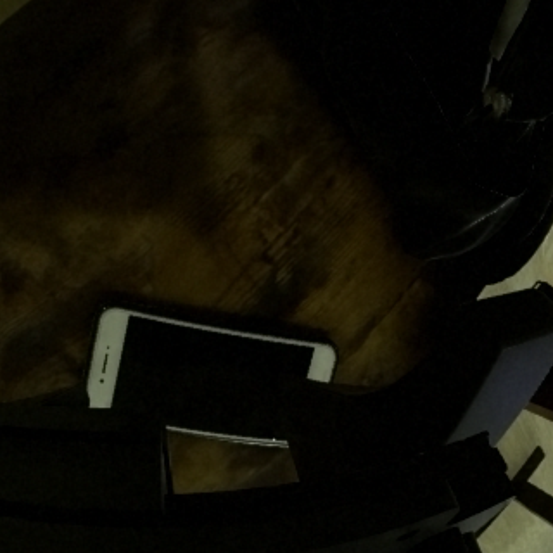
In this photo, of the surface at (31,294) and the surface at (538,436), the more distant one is the surface at (538,436).
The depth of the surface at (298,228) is 0.236 m.
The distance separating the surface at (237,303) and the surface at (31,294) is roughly 0.116 m.
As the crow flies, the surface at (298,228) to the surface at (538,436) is 1.702 m.
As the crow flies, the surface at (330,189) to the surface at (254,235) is 0.054 m.
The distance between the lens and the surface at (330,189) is 0.239 m.
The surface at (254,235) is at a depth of 0.229 m.
